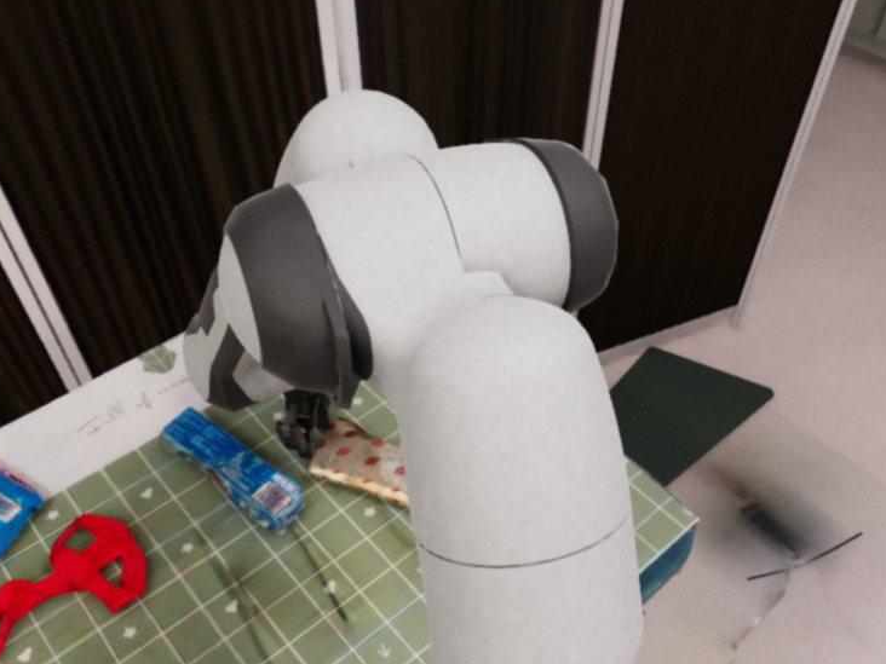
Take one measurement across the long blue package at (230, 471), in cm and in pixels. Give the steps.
True size ≈ 5.8 cm
Endpoints: (219, 486), (249, 449)
Apparent size = √((249 − 219)² + (486 − 449)²) = 48 px
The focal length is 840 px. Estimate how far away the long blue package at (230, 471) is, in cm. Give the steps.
Distance = focal length × true size / apparent size = 840 × 5.8 / 48 = 101.5 cm
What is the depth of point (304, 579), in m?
0.96
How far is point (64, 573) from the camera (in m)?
0.95
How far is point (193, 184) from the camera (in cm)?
132.0
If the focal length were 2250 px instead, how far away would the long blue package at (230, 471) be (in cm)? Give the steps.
Distance = focal length × true size / apparent size = 2250 × 5.8 / 48 = 271.9 cm
